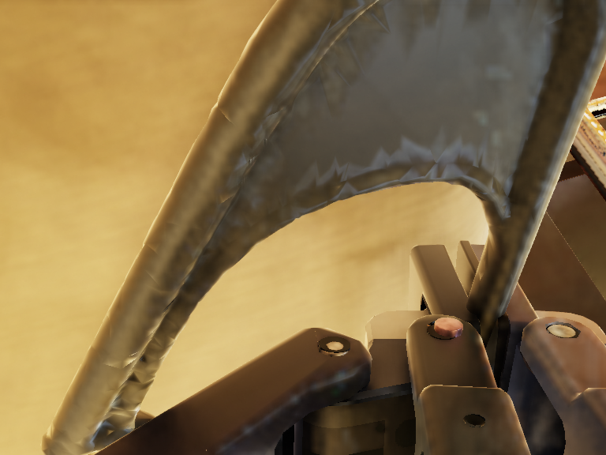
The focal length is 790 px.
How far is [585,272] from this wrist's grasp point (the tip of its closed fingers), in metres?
0.301

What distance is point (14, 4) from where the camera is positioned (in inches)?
4.24

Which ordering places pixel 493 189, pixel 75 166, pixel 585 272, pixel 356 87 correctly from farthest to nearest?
pixel 585 272 → pixel 75 166 → pixel 493 189 → pixel 356 87

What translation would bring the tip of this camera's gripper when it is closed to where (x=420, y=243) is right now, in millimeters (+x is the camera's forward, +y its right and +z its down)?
(6, -5, -9)

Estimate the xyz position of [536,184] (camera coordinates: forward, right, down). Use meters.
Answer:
(0.108, 0.032, -0.006)

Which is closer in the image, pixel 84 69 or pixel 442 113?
pixel 442 113

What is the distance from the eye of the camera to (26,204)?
5.29 inches

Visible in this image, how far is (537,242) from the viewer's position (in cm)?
46.1

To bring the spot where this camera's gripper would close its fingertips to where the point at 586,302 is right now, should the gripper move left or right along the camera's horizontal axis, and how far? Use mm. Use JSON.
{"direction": "right", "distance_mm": 123}

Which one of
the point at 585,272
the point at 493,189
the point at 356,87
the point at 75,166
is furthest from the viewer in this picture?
the point at 585,272

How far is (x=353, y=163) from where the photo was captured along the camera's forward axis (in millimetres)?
95

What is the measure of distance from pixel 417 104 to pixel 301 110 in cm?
1.4

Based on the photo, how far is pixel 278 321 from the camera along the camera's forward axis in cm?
17.9

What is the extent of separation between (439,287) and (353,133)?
0.208 feet

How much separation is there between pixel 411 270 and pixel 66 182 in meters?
0.072

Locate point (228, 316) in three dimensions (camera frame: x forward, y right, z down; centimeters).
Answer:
(17.2, -1.6, 1.9)

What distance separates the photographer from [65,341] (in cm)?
16.3

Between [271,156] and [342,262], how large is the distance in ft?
0.280

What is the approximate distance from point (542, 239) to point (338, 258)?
0.320 meters

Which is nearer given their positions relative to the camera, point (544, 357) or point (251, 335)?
point (544, 357)

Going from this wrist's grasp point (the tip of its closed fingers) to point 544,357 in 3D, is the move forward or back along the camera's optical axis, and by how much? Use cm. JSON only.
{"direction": "back", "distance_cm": 5.4}

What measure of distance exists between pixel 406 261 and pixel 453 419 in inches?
3.38

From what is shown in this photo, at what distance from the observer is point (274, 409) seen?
0.106 m

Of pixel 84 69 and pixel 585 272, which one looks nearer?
pixel 84 69

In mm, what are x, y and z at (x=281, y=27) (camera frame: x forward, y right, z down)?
(75, -2, -19)

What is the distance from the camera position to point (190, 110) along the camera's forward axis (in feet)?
0.427

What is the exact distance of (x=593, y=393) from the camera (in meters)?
0.103
